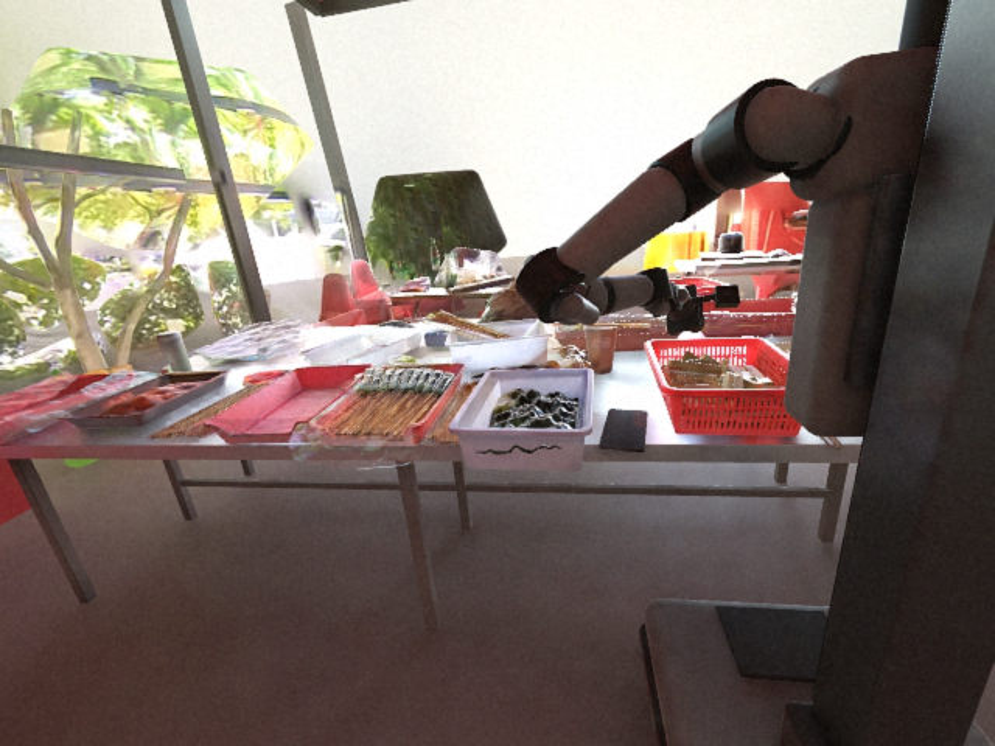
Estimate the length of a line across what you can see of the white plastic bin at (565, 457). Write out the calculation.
Real span ≈ 24.3 cm
Opposite edges: (452, 420), (592, 420)
Apparent span = 592 - 452 = 140 px
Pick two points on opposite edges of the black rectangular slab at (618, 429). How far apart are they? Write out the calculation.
Real span ≈ 8.3 cm
Opposite edges: (603, 428), (646, 432)
Apparent span = sqrt((646 - 603)^2 + (432 - 428)^2) = 43 px
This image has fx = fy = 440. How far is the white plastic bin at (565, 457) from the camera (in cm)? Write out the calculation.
Depth = focal length * real span / apparent span = 440 * 24.3 / 140 = 76.4 cm
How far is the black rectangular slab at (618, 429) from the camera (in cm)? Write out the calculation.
Depth = focal length * real span / apparent span = 440 * 8.3 / 43 = 84.9 cm
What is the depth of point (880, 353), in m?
0.47
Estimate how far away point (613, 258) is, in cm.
57.6
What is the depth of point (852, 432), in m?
0.53
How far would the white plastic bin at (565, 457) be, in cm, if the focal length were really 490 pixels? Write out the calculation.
Depth = focal length * real span / apparent span = 490 * 24.3 / 140 = 85.0 cm
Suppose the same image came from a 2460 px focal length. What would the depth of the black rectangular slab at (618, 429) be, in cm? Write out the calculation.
Depth = focal length * real span / apparent span = 2460 * 8.3 / 43 = 474.8 cm
